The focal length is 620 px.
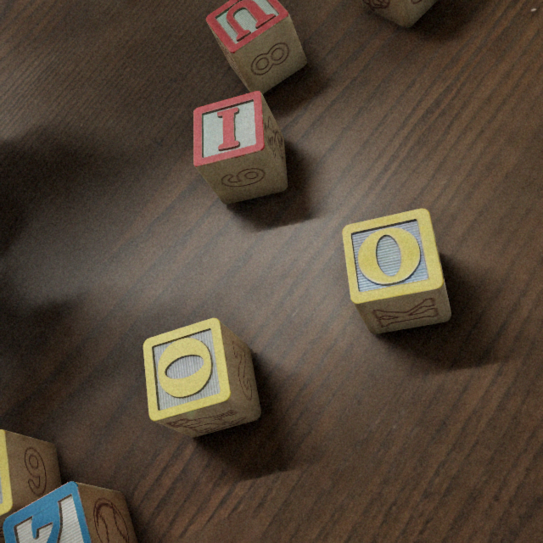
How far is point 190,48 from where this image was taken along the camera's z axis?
1.047 feet

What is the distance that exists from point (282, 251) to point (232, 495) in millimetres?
94

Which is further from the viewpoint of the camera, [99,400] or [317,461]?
[99,400]

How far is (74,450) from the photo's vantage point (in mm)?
244

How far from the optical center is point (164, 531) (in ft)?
0.720

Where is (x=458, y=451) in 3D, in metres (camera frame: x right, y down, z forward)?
(0.060, 0.058, 0.199)

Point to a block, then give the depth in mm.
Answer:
(196,374), 206 mm

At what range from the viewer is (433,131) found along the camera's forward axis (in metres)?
0.252

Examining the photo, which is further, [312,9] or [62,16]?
[62,16]

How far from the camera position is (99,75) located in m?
0.334

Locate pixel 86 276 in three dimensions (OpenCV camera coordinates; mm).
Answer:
(-83, 2, 279)

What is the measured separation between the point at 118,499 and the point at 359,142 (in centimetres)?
16.8

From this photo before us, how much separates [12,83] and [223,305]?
20.6cm

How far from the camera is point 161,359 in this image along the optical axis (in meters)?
0.213

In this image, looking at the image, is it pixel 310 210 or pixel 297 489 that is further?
pixel 310 210

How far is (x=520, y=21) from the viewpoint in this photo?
26.0 cm

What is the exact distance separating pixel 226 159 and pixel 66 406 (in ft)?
0.392

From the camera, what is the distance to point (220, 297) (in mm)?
252
